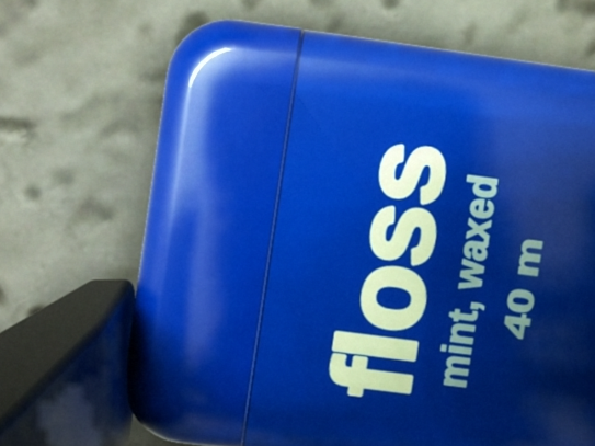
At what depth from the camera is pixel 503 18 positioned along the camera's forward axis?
121 mm

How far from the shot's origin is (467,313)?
0.336 ft

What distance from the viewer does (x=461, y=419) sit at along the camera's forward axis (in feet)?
0.340

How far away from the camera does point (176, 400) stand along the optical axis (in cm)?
10.4

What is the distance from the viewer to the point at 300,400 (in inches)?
4.09

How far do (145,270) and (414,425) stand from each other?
29 mm

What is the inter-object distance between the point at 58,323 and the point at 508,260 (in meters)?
0.041

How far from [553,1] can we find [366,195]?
0.123 ft

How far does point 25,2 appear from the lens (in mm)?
122

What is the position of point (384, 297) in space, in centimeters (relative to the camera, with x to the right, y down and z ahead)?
(0.8, 0.7, 10.3)

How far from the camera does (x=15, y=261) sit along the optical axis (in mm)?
125

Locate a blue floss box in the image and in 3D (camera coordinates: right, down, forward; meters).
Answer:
(329,278), at (0.003, 0.005, 0.102)

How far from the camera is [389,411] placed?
0.104 meters

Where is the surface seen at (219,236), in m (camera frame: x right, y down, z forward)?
(-0.007, 0.001, 0.102)
